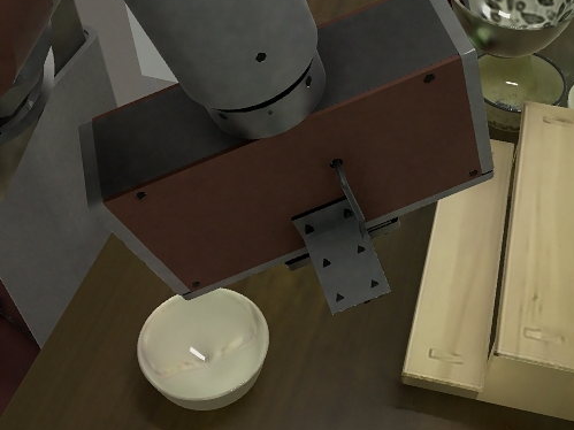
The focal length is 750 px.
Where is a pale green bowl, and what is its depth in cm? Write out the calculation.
Position in the image: (200, 370)
Opposite edges: (159, 392), (250, 301)
Size in the image = sqrt((250 - 159)**2 + (392 - 301)**2) = 129 px
True size ~ 10.7 cm
Depth = focal length * true size / size in the image = 750 * 10.7 / 129 = 62.2 cm
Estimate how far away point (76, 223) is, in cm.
77.9
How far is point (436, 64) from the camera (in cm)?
26.8
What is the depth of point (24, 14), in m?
0.126
